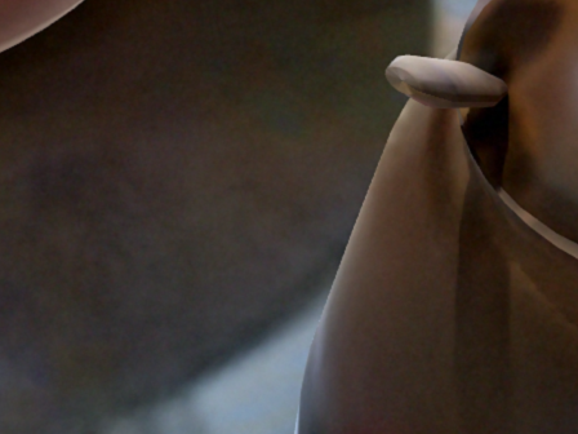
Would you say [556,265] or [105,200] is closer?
[556,265]

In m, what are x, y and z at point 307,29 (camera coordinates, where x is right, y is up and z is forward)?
(0.004, 0.036, 0.623)

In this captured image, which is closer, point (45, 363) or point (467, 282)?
point (467, 282)

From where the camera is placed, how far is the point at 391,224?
48.6 centimetres

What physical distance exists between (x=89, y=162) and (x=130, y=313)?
0.036m

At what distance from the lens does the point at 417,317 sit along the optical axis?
0.477 m

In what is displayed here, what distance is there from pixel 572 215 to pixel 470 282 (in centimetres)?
2.1

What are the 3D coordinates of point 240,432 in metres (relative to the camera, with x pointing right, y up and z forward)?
(-0.008, -0.037, 0.561)

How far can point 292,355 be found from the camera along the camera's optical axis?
1.875 ft

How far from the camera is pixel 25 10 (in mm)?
586

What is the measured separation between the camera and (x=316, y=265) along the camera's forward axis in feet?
1.919

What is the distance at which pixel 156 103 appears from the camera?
2.002ft

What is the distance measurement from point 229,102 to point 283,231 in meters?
0.033

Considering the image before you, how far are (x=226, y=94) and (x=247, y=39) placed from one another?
0.015 meters

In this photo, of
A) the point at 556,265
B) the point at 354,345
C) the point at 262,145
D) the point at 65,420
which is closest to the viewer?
the point at 556,265

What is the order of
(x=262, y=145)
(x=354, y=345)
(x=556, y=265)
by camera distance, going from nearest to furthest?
1. (x=556, y=265)
2. (x=354, y=345)
3. (x=262, y=145)

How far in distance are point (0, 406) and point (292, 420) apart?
5.0 cm

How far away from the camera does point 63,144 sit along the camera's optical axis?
1.981ft

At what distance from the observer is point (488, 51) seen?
477 millimetres

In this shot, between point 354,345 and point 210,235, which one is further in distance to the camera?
point 210,235

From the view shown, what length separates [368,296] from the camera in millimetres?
490

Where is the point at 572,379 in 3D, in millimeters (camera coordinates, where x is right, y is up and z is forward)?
(40, -23, 461)

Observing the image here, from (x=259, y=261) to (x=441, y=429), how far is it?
11.5 cm
